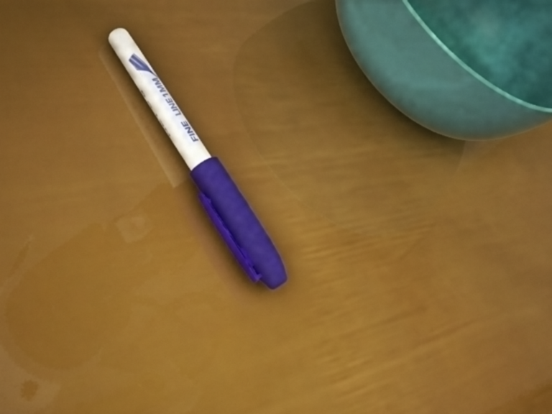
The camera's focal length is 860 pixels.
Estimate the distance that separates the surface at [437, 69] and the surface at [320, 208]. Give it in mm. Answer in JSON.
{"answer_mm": 97}
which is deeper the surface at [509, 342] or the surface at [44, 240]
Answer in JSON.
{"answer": "surface at [509, 342]"}
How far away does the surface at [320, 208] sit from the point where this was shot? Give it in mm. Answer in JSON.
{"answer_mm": 429}
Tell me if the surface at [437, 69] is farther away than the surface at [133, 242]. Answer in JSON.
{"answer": true}
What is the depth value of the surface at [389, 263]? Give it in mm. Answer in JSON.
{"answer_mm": 438}
